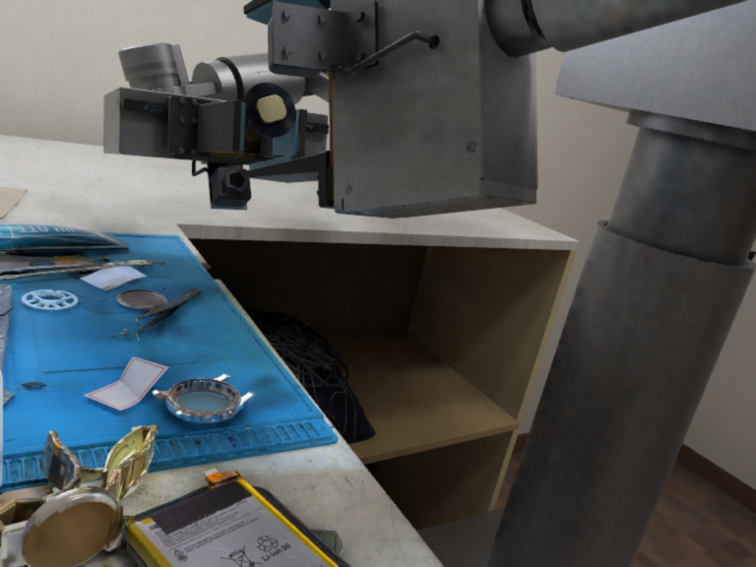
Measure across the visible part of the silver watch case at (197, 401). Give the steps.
Physical size ≈ 5.2 cm
Endpoints: (166, 406), (253, 393)
Size in pixels = √((253 − 166)² + (406 − 393)²) = 88 px
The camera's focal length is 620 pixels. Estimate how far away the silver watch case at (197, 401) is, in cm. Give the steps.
Depth = focal length × physical size ÷ size in pixels = 620 × 5.2 ÷ 88 = 36.6 cm
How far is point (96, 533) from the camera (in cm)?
25.6
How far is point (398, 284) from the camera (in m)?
1.545
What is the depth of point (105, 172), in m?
0.917
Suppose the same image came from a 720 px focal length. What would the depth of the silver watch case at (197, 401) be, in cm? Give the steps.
Depth = focal length × physical size ÷ size in pixels = 720 × 5.2 ÷ 88 = 42.5 cm
